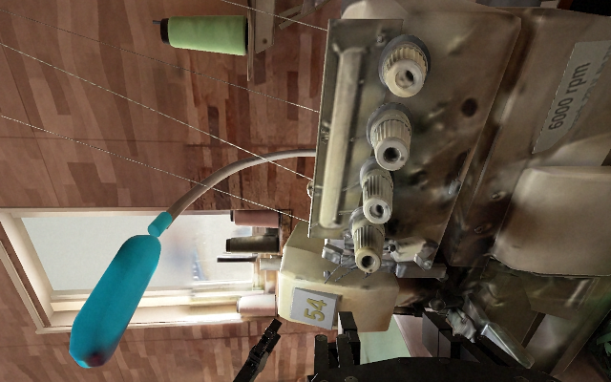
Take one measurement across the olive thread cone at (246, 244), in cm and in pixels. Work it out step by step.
Real span ≈ 12.0 cm
Endpoints: (226, 244), (278, 244)
Span in the image = 278 − 226 = 52 px
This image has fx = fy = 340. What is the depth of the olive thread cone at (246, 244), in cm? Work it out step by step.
Distance from the camera = focal length × real span ÷ span in the image = 340 × 12.0 ÷ 52 = 78.5 cm
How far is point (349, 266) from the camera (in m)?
0.237
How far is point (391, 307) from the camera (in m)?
0.241
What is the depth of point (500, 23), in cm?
16.8
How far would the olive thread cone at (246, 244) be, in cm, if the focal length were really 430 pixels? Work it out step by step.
Distance from the camera = focal length × real span ÷ span in the image = 430 × 12.0 ÷ 52 = 99.2 cm
